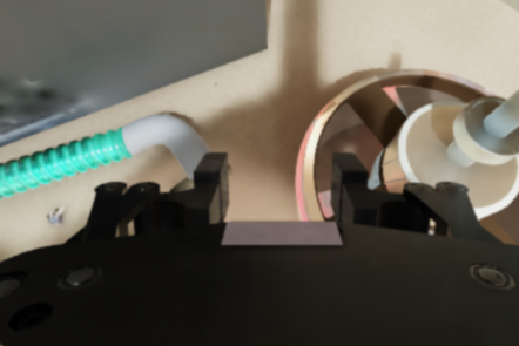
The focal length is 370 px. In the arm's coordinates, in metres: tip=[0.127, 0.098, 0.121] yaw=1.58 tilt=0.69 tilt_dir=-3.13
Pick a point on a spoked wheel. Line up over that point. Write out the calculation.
Spoked wheel: pixel (427, 143)
Where the gripper would land: (276, 245)
Error right in the image ≈ 0.069 m
Error up in the image ≈ 0.030 m
Image right, in the arm's axes = (cos(yaw), sin(yaw)) = (cos(1.58), sin(1.58)) = (-0.009, 1.000)
Image up, in the arm's axes = (-sin(yaw), cos(yaw)) = (-1.000, -0.009)
Move = error right * image right + error up * image up = 0.069 * (-0.009, 1.000) + 0.030 * (-1.000, -0.009) = (-0.031, 0.069) m
Goal = tip + move = (0.127, 0.098) + (-0.031, 0.069) = (0.096, 0.167) m
Length of the move = sqrt((-0.031)^2 + 0.069^2) = 0.076 m
Lined up already (within 0.02 m)? 0.076 >= 0.02, so no
